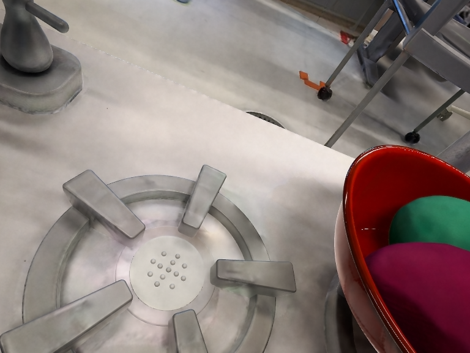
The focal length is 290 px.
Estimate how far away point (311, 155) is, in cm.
27.9
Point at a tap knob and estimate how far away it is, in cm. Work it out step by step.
Position in the image: (19, 26)
Edges: (32, 72), (36, 3)
Apparent span = √((36 − 32)² + (72 − 3)²) = 69 px
Actual span ≈ 4.4 cm
Depth = focal length × actual span ÷ apparent span = 290 × 4.4 ÷ 69 = 18.5 cm
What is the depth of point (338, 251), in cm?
14.8
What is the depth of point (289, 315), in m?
0.178
